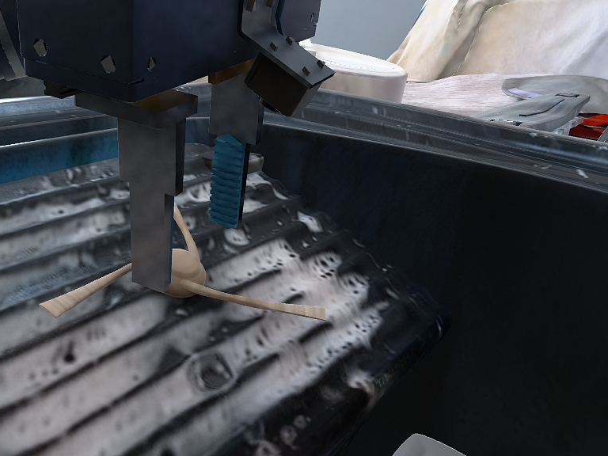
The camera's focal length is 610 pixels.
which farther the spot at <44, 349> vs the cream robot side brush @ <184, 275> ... the cream robot side brush @ <184, 275>
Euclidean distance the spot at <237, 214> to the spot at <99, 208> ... 8 centimetres
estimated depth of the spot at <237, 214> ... 32 centimetres
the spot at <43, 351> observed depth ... 24 centimetres
